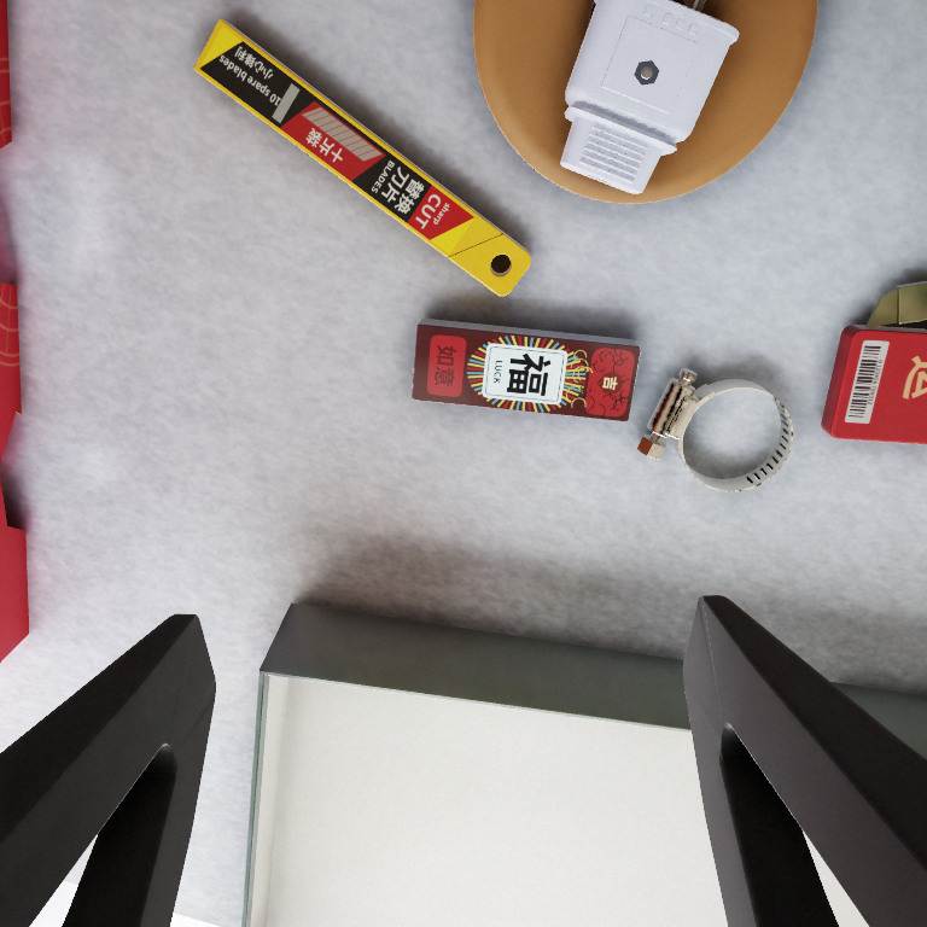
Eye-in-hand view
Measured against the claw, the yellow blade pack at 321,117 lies left.
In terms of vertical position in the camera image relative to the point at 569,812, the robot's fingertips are further up.
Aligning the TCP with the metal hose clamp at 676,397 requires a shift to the right.
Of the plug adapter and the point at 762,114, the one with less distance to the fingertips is the plug adapter.
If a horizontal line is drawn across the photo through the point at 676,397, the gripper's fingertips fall below it.
